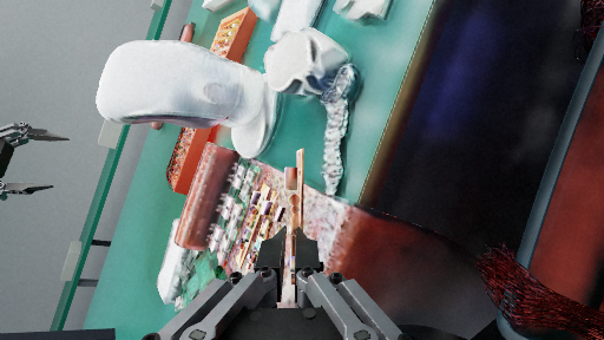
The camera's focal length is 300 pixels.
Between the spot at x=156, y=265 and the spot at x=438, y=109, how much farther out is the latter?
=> 16.7 in
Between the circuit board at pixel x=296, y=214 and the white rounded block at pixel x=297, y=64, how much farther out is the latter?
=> 3.1 in
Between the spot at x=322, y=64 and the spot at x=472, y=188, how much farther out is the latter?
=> 25.4 in
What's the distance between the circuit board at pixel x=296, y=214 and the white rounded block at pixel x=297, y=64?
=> 5.9 in
